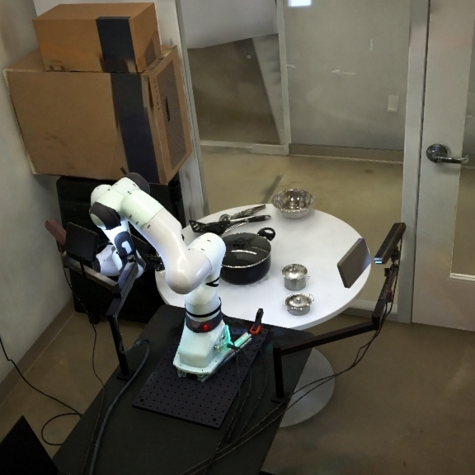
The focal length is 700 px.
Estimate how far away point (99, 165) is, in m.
3.267
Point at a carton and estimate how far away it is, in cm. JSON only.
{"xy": [148, 108], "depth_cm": 298.4}
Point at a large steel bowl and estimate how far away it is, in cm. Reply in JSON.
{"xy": [294, 209], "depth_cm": 311.3}
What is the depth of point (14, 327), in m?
3.496
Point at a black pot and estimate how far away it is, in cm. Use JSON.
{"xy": [227, 273], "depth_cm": 278.6}
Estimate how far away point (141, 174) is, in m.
3.203
